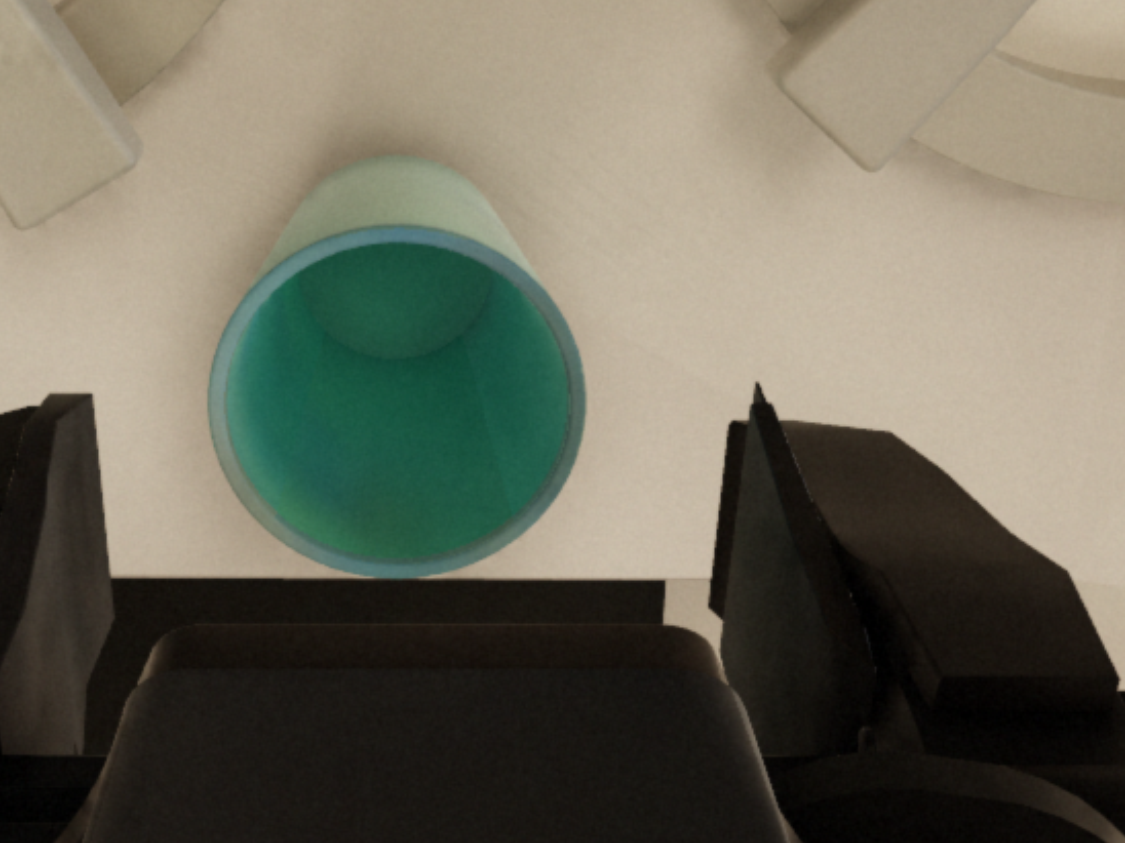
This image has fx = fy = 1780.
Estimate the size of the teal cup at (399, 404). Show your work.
Physical size ~ 4.2 cm
Edges: (283, 230), (497, 551)
Size in pixels = sqrt((497 - 283)**2 + (551 - 230)**2) = 386 px
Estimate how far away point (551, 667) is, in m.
0.078
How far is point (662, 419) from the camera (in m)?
0.248
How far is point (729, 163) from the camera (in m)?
0.235
